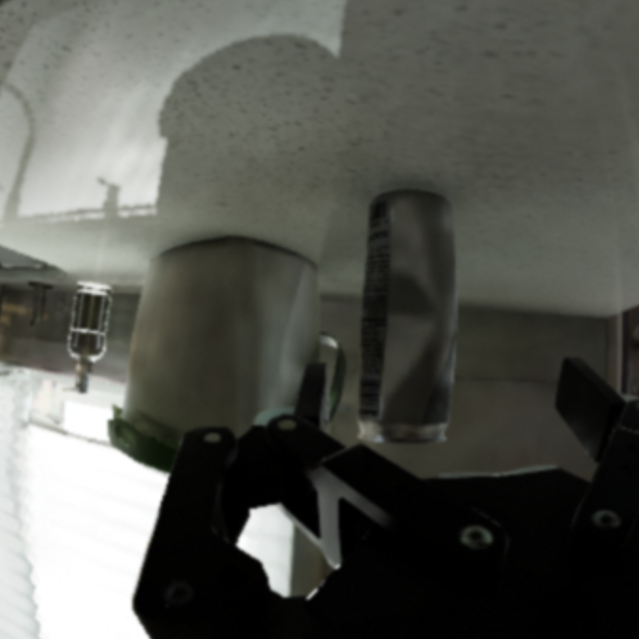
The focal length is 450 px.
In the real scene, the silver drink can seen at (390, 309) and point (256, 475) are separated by 17.4 cm, point to point.
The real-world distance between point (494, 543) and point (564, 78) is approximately 17.0 cm.
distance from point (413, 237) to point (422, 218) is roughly 1.3 cm
